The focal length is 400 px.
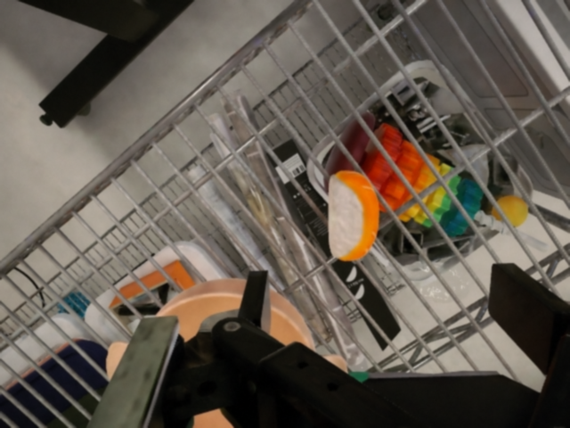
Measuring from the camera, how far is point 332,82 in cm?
25.8

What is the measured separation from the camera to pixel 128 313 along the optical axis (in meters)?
0.702

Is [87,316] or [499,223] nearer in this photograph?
[499,223]

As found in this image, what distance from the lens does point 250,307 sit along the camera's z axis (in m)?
0.125

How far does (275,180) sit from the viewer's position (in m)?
0.816

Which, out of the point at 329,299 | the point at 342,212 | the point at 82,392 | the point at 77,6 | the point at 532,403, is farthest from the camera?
the point at 329,299

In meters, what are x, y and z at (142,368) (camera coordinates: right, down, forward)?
(-0.032, 0.034, 0.088)

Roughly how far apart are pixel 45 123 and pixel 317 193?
0.667 metres

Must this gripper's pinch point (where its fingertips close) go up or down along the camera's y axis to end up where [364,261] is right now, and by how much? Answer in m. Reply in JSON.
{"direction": "down", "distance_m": 0.072}

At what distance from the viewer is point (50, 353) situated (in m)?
0.319

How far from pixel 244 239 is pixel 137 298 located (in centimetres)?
24.9

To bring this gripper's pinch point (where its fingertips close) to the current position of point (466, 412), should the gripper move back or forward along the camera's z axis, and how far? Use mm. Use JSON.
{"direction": "back", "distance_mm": 87}

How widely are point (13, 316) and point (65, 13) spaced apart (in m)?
0.487

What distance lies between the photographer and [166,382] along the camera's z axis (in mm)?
94

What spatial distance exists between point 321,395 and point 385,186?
590 millimetres

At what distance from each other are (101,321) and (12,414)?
0.247m

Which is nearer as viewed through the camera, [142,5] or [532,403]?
[532,403]

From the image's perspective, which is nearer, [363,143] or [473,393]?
[473,393]

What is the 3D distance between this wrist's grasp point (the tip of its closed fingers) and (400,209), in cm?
12.7

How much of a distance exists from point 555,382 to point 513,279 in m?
0.063

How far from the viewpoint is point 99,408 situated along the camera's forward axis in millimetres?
77

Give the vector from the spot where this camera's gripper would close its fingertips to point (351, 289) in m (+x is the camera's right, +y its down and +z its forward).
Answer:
(0.098, 0.126, 0.635)

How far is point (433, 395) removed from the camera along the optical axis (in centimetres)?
8.6

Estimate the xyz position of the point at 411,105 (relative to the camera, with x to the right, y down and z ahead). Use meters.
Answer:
(0.215, -0.184, 0.672)

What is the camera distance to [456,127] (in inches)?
29.27

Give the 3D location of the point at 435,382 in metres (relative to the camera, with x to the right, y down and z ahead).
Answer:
(0.034, 0.038, 0.090)

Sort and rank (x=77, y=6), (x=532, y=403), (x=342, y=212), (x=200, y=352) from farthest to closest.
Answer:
1. (x=77, y=6)
2. (x=342, y=212)
3. (x=200, y=352)
4. (x=532, y=403)
